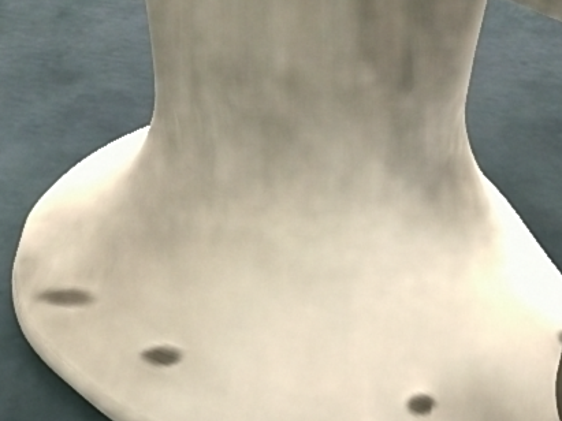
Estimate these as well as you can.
Please determine whether the spot at pixel <264, 88> is closer to the camera than the spot at pixel <348, 300>.
[a] Yes
[b] No
Answer: [a] Yes
distance from camera to the spot at pixel <248, 81>?
[a] 70 mm
[b] 324 mm
[c] 151 mm
[d] 33 mm
Answer: [c] 151 mm
Measure the straight-line distance from the spot at pixel <125, 205> to the spot at pixel <348, 300>.
[a] 97 mm
[b] 60 mm
Answer: [b] 60 mm
